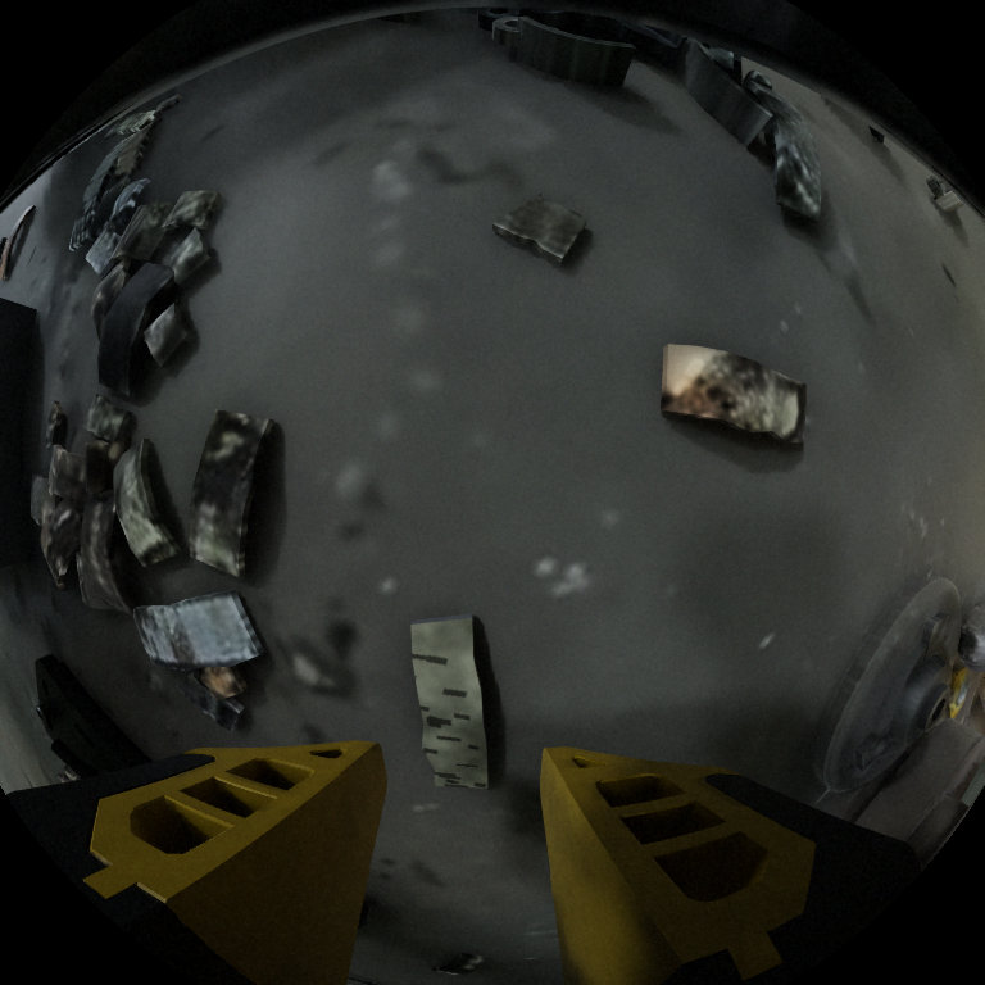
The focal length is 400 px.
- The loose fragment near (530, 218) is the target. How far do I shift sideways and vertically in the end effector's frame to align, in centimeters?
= 1.7 to the right, 13.0 up
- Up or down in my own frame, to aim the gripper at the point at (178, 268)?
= up
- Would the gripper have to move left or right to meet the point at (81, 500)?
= left
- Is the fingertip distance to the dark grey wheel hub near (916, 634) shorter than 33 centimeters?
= Yes
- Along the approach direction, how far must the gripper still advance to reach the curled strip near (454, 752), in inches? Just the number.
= 0.9
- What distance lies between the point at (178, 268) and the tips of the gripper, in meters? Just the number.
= 0.162
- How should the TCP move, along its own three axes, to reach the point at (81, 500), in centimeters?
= 14.5 to the left, 5.3 up, 2.3 forward
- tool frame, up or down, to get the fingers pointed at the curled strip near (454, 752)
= down
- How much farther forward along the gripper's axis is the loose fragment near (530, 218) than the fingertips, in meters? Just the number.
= 0.028
